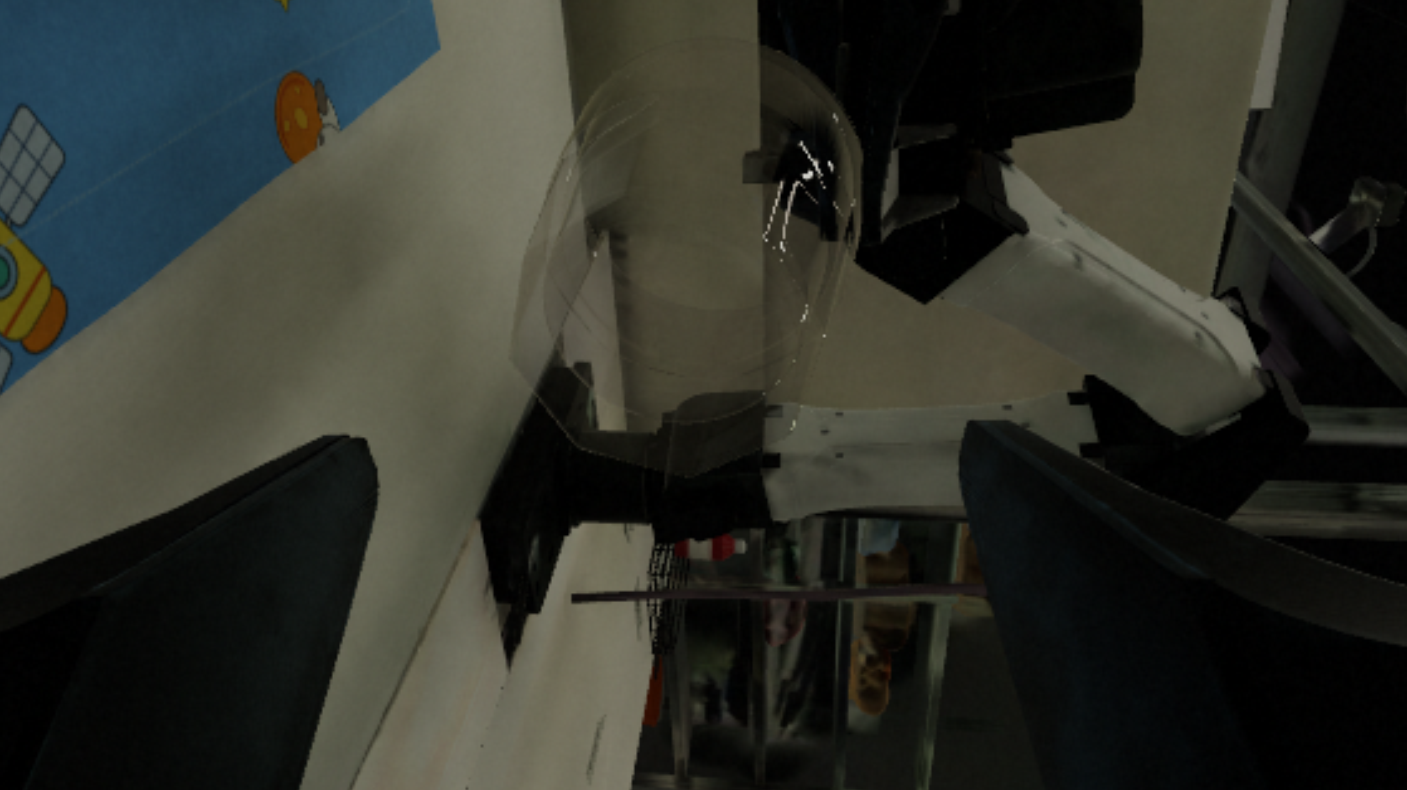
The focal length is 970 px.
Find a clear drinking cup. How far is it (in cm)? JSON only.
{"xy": [703, 172], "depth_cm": 19.3}
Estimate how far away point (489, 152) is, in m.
0.569
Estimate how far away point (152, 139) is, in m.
0.275
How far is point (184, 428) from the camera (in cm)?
29.5
